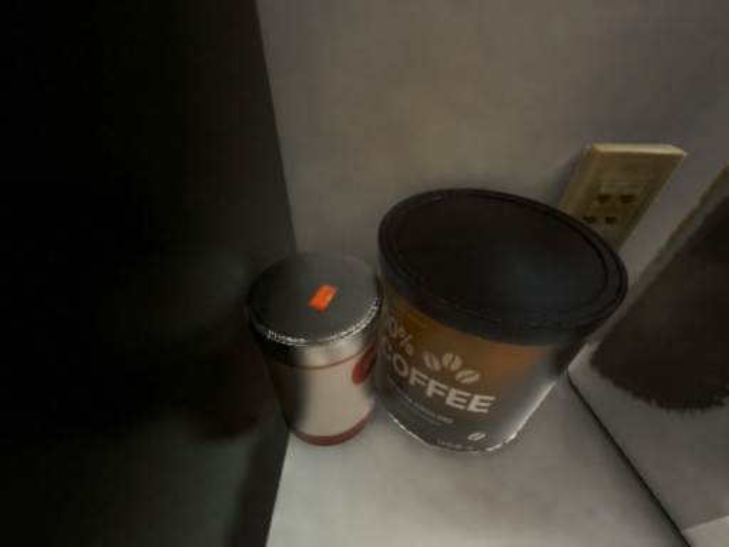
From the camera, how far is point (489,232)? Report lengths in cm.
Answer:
Approximately 22.4 cm
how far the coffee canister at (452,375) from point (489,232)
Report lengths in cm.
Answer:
Approximately 10.4 cm
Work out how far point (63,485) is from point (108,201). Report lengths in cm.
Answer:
Approximately 8.3 cm
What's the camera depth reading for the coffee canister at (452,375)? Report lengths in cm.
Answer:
Approximately 19.7 cm
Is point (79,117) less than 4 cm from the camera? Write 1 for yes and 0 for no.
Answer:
0
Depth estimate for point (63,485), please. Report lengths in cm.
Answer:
Approximately 8.6 cm
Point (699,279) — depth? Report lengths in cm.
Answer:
Approximately 19.4 cm
